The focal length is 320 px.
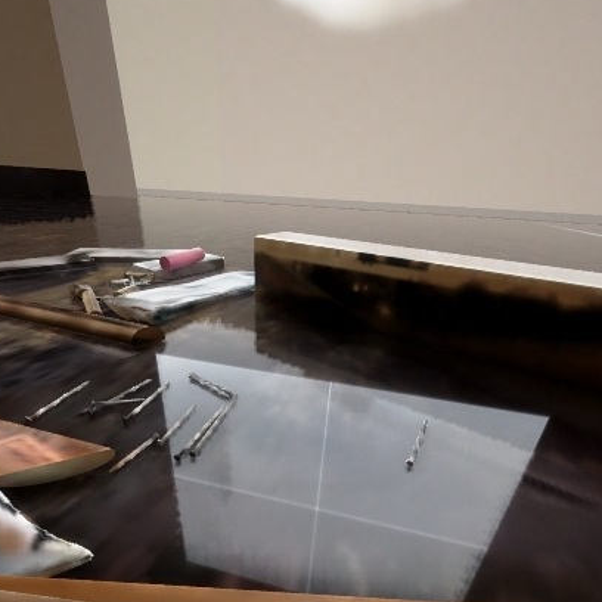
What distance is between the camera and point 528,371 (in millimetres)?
180

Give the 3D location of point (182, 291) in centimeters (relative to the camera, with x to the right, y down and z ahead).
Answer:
(-9.6, -0.4, 25.6)

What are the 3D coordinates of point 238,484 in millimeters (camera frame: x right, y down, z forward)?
(-20, 61, 97)

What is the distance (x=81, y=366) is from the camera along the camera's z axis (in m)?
0.16

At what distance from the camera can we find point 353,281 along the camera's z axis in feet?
0.72

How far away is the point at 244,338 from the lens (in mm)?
199

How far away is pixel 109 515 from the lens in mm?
85

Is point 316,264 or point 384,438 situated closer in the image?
point 384,438

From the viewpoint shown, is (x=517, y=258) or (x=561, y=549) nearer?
(x=561, y=549)

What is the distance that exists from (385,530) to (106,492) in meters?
0.09

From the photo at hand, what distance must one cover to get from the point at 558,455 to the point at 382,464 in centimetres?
7.0

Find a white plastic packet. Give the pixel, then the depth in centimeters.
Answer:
(161, 309), 21.3 centimeters

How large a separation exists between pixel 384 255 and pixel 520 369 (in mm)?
102

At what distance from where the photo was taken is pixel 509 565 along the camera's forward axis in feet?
0.26

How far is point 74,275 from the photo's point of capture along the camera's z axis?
312 millimetres

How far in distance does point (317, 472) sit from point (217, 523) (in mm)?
36

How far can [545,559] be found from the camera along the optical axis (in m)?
0.08
